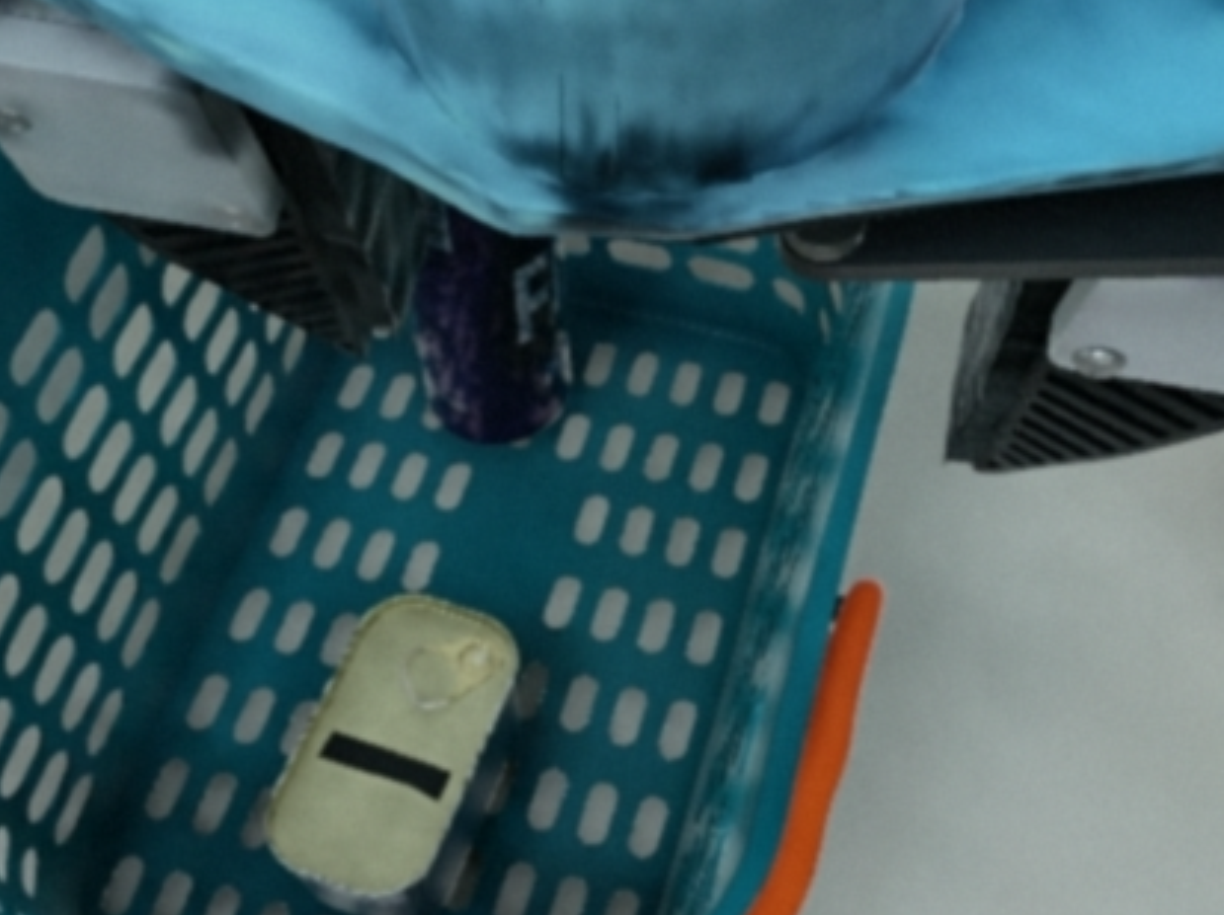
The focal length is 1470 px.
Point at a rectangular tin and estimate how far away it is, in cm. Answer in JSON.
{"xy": [434, 667], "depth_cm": 47.7}
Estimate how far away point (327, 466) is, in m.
0.581
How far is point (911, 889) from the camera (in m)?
0.337
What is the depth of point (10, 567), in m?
0.436
